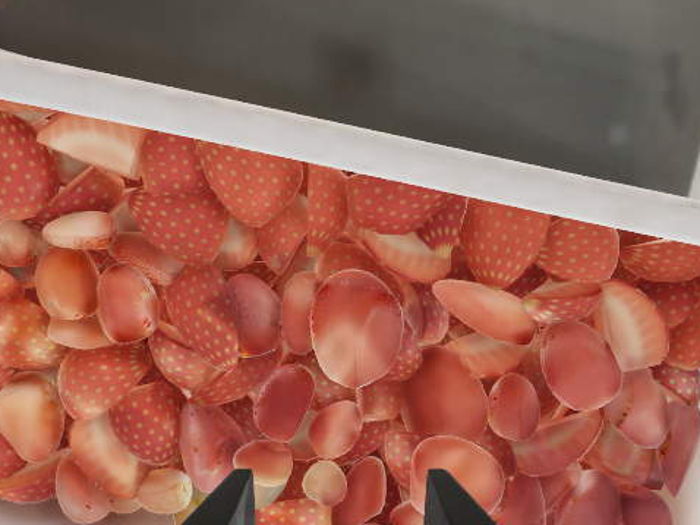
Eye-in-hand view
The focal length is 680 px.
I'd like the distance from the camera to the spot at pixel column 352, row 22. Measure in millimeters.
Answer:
236 millimeters
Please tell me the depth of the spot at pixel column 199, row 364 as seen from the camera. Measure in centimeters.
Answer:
20.5 centimeters
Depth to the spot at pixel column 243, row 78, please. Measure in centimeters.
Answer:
24.1 centimeters
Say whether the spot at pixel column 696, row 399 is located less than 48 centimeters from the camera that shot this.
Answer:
yes
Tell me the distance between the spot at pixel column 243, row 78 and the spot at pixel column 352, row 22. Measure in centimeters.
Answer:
4.3 centimeters
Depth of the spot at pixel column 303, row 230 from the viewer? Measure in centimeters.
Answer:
19.6 centimeters
